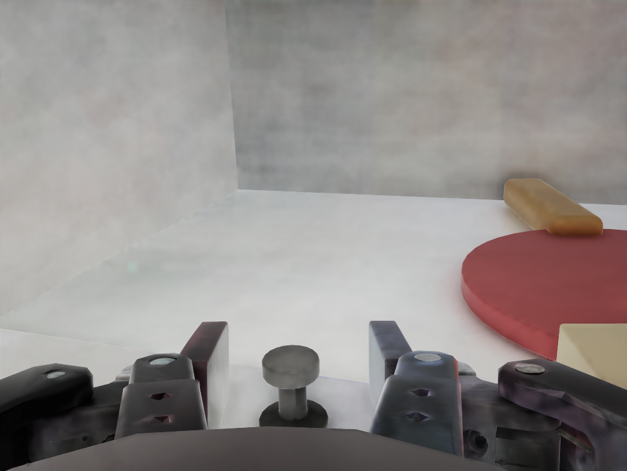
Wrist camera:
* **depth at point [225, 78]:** 47.2 centimetres
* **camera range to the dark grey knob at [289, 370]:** 15.6 centimetres
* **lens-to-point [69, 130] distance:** 30.5 centimetres
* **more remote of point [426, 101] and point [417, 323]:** point [426, 101]
